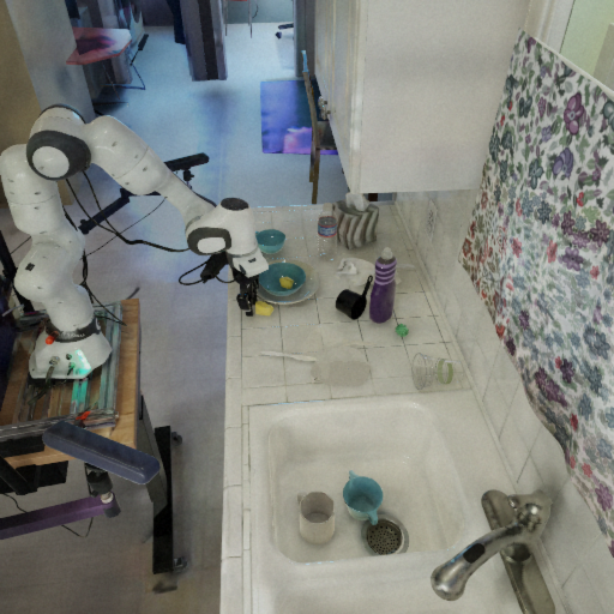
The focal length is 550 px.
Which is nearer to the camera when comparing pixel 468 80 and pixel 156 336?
pixel 468 80

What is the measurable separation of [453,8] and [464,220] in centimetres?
53.7

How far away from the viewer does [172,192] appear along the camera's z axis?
1394 millimetres

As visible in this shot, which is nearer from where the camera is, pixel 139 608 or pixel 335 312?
pixel 335 312

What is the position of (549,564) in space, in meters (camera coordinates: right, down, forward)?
(0.466, 0.493, 1.059)

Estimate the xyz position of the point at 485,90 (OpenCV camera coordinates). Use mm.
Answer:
(345, -420, 1071)

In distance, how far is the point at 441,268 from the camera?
62.99 inches

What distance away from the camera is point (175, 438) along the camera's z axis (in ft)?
7.604

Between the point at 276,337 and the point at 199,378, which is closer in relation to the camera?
the point at 276,337

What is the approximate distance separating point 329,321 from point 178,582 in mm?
1108

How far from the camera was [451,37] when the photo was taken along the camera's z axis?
100.4 centimetres

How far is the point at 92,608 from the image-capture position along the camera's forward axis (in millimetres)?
1869

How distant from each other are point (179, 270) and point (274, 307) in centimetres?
180.4

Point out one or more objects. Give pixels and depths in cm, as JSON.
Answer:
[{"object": "faucet", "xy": [540, 503], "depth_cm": 93.5}, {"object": "purple soap bottle", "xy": [384, 287], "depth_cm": 149.9}, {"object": "black scooper", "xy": [347, 301], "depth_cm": 156.3}]

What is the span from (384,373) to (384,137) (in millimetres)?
612

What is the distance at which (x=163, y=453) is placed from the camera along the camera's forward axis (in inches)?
87.72

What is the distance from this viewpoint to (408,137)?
44.11 inches

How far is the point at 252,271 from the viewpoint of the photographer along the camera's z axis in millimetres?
1416
